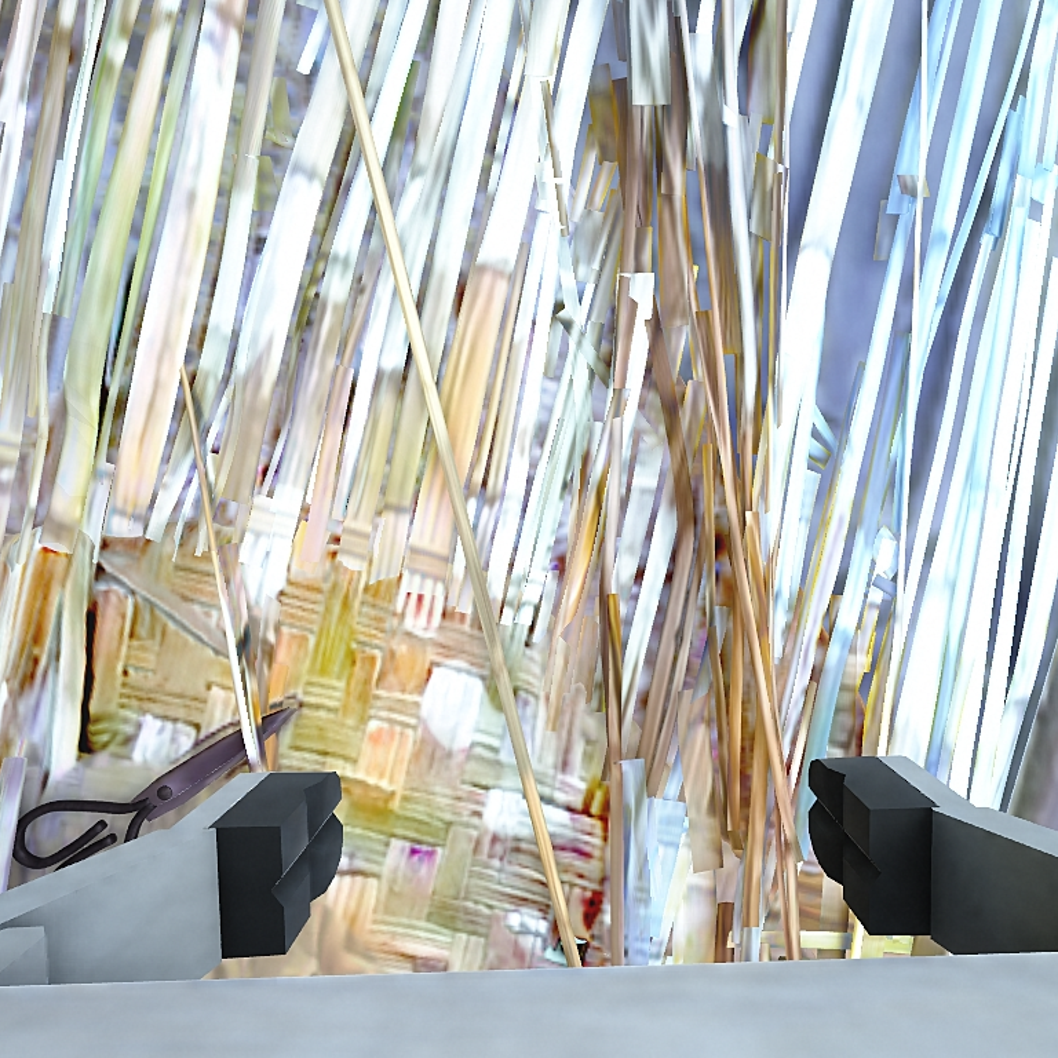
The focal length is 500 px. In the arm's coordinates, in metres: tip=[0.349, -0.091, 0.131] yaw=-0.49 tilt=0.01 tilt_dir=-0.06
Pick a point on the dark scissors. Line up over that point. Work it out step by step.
Dark scissors: at (214, 761)
Where the gripper would land: (567, 598)
Error right in the picture ≈ -0.207 m
Error up in the picture ≈ -0.092 m
Picture right, in the arm's axes = (cos(yaw), sin(yaw)) = (cos(-0.49), sin(-0.49)) = (0.882, -0.471)
Picture up, in the arm's axes = (-sin(yaw), cos(yaw)) = (0.471, 0.882)
Move = error right · picture right + error up · picture up = -0.207 · (0.882, -0.471) + (-0.092) · (0.471, 0.882) = (-0.226, 0.016) m
Goal = tip + move = (0.349, -0.091) + (-0.226, 0.016) = (0.123, -0.075) m
Length of the move = √((-0.226)² + 0.016²) = 0.227 m
Lined up before moving (within 0.02 m)? 0.227 ≥ 0.02, so no
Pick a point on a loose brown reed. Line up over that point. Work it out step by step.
Loose brown reed: at (788, 828)
Where the gripper would land: (567, 598)
Error right in the picture ≈ 0.114 m
Error up in the picture ≈ -0.118 m
Picture right, in the arm's axes = (cos(yaw), sin(yaw)) = (cos(-0.49), sin(-0.49)) = (0.882, -0.471)
Picture up, in the arm's axes = (-sin(yaw), cos(yaw)) = (0.471, 0.882)
Move = error right · picture right + error up · picture up = 0.114 · (0.882, -0.471) + (-0.118) · (0.471, 0.882) = (0.045, -0.158) m
Goal = tip + move = (0.349, -0.091) + (0.045, -0.158) = (0.394, -0.249) m
Length of the move = √(0.045² + (-0.158)²) = 0.164 m
Lined up before moving (within 0.02 m)? 0.164 ≥ 0.02, so no
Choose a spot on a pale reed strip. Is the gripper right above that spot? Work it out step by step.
Pale reed strip: at (390, 229)
Where the gripper would land: (567, 598)
Error right in the picture ≈ -0.094 m
Error up in the picture ≈ 0.206 m
Picture right, in the arm's axes = (cos(yaw), sin(yaw)) = (cos(-0.49), sin(-0.49)) = (0.882, -0.471)
Picture up, in the arm's axes = (-sin(yaw), cos(yaw)) = (0.471, 0.882)
Move = error right · picture right + error up · picture up = -0.094 · (0.882, -0.471) + 0.206 · (0.471, 0.882) = (0.014, 0.226) m
Goal = tip + move = (0.349, -0.091) + (0.014, 0.226) = (0.363, 0.135) m
Length of the move = √(0.014² + 0.226²) = 0.226 m
Lined up (within 0.02 m)? 0.226 ≥ 0.02, so no
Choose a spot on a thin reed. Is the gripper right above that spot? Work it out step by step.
Thin reed: at (227, 558)
Where the gripper would land: (567, 598)
Error right in the picture ≈ -0.196 m
Error up in the picture ≈ 0.026 m
Picture right, in the arm's axes = (cos(yaw), sin(yaw)) = (cos(-0.49), sin(-0.49)) = (0.882, -0.471)
Picture up, in the arm's axes = (-sin(yaw), cos(yaw)) = (0.471, 0.882)
Move = error right · picture right + error up · picture up = -0.196 · (0.882, -0.471) + 0.026 · (0.471, 0.882) = (-0.161, 0.115) m
Goal = tip + move = (0.349, -0.091) + (-0.161, 0.115) = (0.188, 0.024) m
Length of the move = √((-0.161)² + 0.115²) = 0.198 m
Lined up (within 0.02 m)? 0.198 ≥ 0.02, so no
